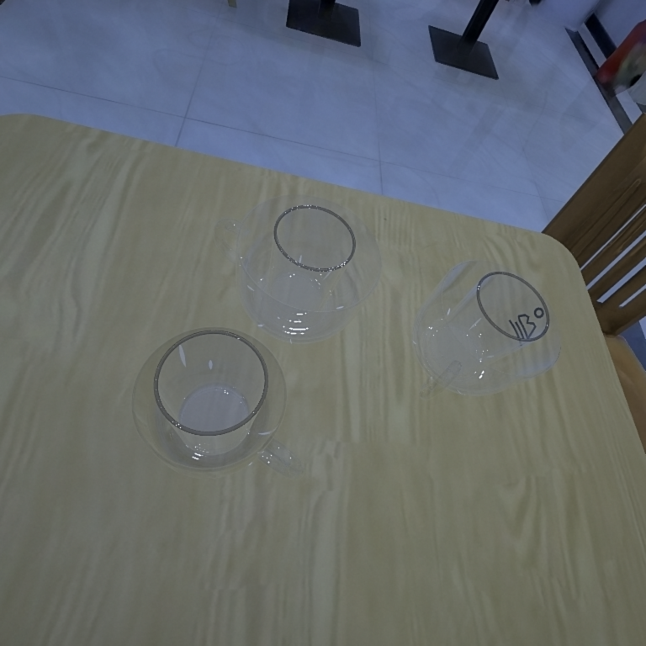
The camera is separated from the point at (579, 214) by 57.5 cm.
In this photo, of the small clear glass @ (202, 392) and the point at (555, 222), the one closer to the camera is the small clear glass @ (202, 392).
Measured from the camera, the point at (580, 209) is 57.2 cm away.
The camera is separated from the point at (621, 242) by 68.5 cm.
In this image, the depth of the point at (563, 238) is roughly 61.0 cm.
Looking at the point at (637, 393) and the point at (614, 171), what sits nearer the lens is the point at (614, 171).
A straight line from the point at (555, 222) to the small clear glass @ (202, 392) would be 62.5 cm long.
